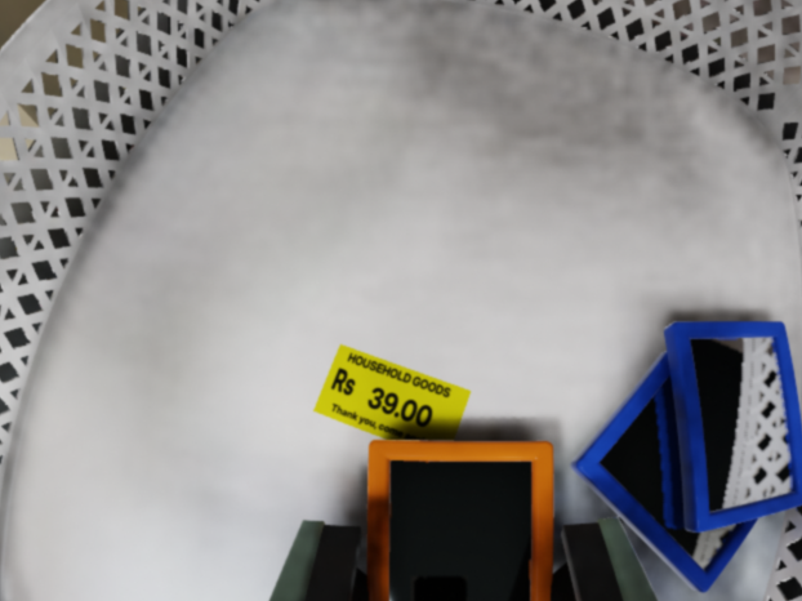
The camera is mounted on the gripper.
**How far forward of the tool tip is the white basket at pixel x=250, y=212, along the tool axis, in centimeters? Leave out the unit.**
6.8

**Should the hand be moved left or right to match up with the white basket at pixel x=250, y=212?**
left

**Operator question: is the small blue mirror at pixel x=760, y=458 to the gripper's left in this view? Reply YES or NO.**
NO.

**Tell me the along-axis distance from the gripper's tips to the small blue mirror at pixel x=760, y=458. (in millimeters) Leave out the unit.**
14

